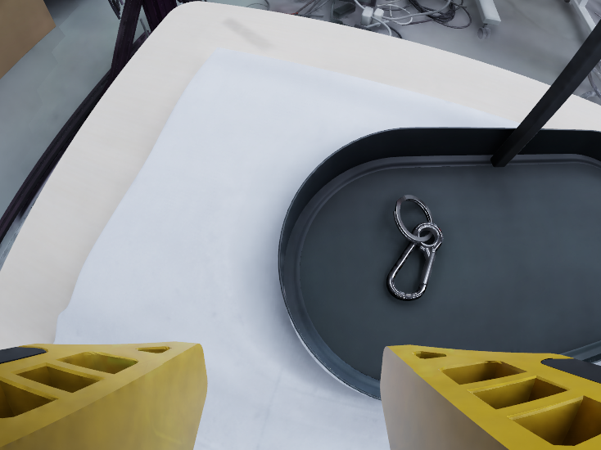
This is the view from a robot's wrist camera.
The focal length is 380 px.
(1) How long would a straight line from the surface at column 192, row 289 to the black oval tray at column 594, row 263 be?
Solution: 10.2 inches
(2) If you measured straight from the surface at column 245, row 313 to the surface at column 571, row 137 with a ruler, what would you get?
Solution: 9.7 inches
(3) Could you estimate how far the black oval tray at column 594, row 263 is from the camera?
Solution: 8.1 inches
